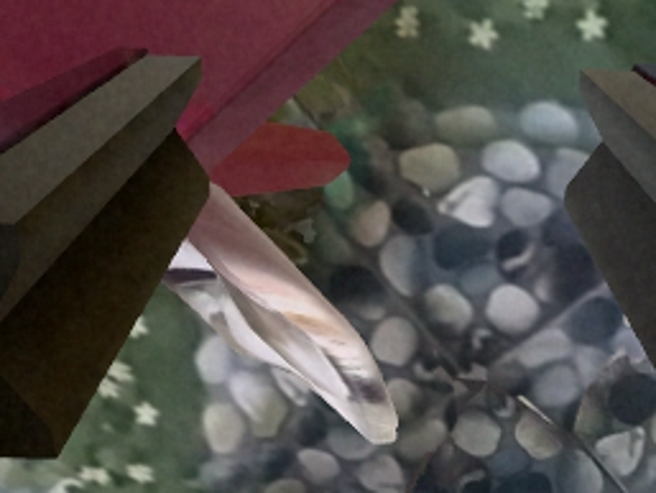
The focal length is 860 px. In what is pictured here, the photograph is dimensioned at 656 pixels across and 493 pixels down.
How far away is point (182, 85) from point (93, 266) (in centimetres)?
3.4

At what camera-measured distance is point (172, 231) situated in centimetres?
10.9

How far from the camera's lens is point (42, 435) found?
6.9 centimetres

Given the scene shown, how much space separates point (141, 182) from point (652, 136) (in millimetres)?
60

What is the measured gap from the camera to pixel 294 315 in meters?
0.35

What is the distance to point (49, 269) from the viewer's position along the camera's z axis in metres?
0.08

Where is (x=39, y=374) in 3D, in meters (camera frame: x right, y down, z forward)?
(-0.023, 0.010, 0.071)

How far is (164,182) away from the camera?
11.4 centimetres

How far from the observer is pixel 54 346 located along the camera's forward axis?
2.94 inches

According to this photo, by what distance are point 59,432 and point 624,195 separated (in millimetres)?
73

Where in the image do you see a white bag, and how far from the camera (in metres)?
(256, 282), 0.338 metres

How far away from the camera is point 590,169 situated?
12.2 cm

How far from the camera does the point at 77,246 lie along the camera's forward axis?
3.42 inches

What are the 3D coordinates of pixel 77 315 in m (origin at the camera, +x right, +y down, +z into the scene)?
(-0.023, 0.006, 0.080)

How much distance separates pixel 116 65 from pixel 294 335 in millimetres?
262
